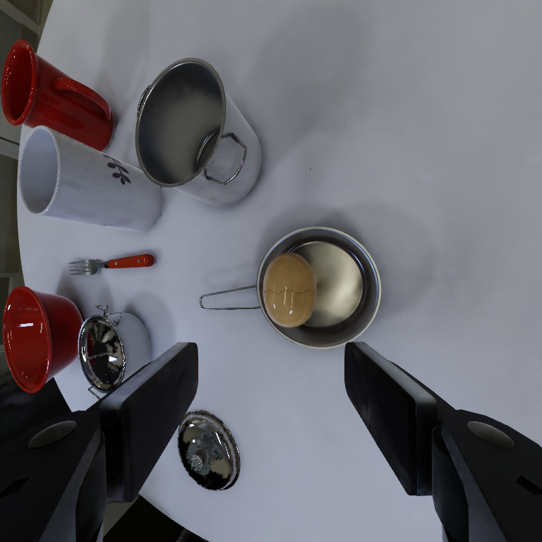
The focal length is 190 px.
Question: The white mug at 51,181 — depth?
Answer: approximately 21.1 centimeters

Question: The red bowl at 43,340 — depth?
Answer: approximately 34.7 centimeters

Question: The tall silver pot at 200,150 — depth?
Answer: approximately 22.3 centimeters

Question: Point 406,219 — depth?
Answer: approximately 15.1 centimeters

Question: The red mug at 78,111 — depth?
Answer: approximately 24.6 centimeters

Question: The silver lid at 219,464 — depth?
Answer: approximately 21.3 centimeters

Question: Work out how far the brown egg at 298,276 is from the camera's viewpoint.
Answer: approximately 14.3 centimeters

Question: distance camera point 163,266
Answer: approximately 25.4 centimeters

